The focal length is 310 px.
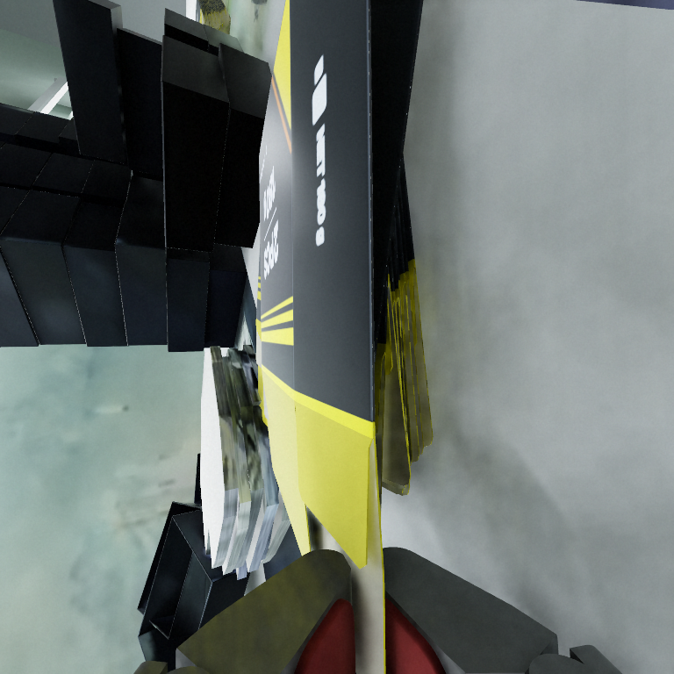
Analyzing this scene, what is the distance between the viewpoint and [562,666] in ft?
0.22

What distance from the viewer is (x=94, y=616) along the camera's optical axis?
580 mm

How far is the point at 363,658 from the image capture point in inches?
3.62

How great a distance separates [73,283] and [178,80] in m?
0.28

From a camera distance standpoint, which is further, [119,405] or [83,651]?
[119,405]

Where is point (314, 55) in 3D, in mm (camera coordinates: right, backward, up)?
(-7, -103, 94)

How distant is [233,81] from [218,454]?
1.173 ft

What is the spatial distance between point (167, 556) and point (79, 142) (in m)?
0.60

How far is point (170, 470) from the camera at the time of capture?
2.592ft

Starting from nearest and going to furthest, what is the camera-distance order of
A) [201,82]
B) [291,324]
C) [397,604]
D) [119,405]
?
[397,604], [291,324], [201,82], [119,405]

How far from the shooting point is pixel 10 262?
1.163 ft

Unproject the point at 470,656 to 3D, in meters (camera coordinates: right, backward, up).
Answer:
(0.031, -0.070, -0.073)

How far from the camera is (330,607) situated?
0.09 meters

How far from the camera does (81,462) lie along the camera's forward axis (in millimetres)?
737

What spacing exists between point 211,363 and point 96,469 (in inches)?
26.34

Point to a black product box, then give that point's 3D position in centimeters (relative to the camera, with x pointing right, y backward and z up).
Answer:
[190, 143], at (-13.8, -29.0, 18.1)

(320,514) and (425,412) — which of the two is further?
(425,412)

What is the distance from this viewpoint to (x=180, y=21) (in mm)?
446
